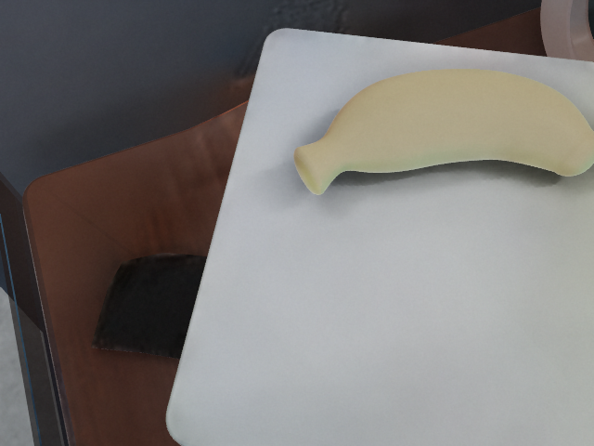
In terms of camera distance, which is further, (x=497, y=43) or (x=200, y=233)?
(x=497, y=43)

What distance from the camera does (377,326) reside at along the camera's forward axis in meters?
0.216

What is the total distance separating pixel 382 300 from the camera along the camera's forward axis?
21.9cm

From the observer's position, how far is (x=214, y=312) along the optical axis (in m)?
0.220

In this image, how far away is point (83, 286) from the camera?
13.20 inches

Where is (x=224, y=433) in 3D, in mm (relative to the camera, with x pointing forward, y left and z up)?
(204, 21, -61)

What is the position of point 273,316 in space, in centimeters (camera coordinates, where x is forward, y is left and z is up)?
(21.9, 0.7, -2.9)

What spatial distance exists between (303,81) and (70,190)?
15.9 centimetres

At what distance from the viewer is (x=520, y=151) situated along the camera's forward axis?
0.222m

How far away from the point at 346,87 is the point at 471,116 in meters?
0.052

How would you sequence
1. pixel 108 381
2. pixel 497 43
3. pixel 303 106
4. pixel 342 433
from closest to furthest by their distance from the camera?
pixel 342 433 < pixel 303 106 < pixel 108 381 < pixel 497 43

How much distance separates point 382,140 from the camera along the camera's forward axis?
21.9 centimetres

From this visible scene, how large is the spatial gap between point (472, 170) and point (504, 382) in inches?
2.79

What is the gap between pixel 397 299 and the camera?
8.62 inches

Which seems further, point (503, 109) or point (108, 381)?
point (108, 381)

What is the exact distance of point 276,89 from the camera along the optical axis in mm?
255
